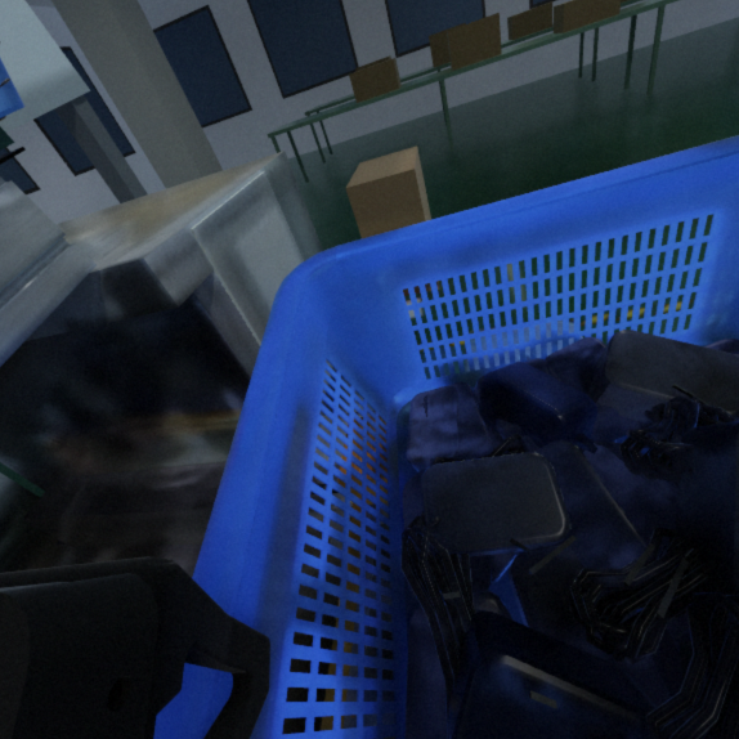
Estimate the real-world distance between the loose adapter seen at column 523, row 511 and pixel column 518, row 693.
roughly 6.1 cm

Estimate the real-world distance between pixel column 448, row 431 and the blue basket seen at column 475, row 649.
roughly 13.2 cm

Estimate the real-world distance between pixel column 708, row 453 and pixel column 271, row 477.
roughly 15.8 cm

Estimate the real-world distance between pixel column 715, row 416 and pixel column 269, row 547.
roughly 19.4 cm

